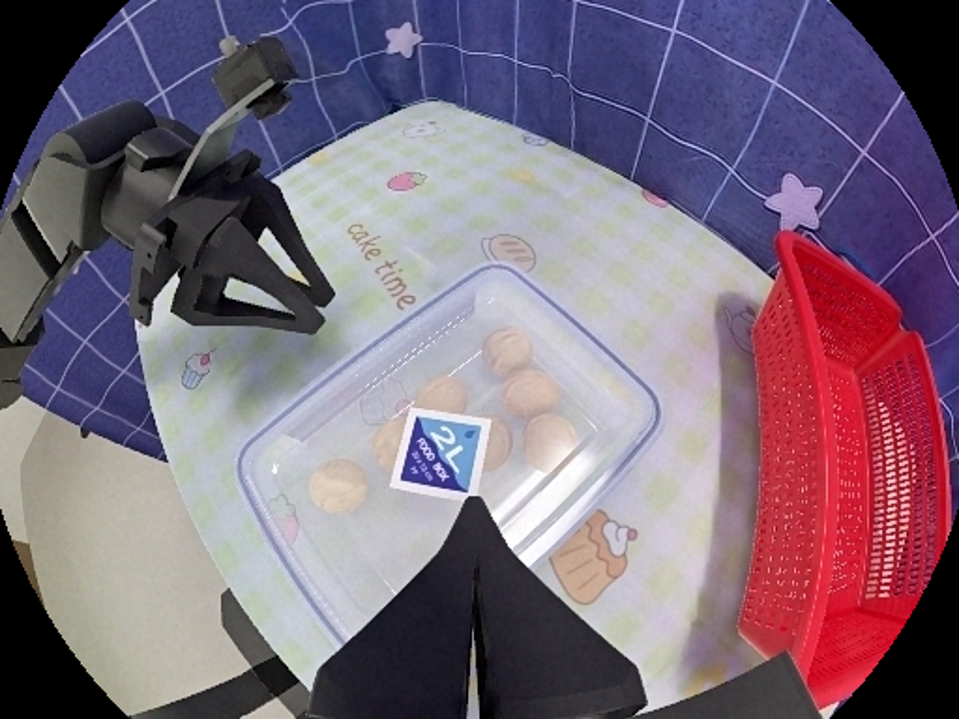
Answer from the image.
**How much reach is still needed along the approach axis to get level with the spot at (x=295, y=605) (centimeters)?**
The spot at (x=295, y=605) is 2.7 cm ahead.

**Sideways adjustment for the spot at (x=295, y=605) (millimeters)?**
I'd say 130 mm left.

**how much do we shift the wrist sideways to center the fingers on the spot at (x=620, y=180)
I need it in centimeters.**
About 18.7 cm right, I think.

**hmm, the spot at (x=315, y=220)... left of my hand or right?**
Left, as far as I can tell.

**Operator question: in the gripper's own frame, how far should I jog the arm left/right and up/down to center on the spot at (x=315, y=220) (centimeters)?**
Move the gripper 18.5 cm left and 11.1 cm up.

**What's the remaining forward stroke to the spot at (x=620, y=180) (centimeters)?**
34.8 cm.

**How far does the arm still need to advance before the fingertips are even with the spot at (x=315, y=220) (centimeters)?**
30.8 cm ahead.

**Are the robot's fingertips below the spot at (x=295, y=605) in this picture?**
No.

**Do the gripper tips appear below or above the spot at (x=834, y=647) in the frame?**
The gripper tips appear above the spot at (x=834, y=647) in the frame.

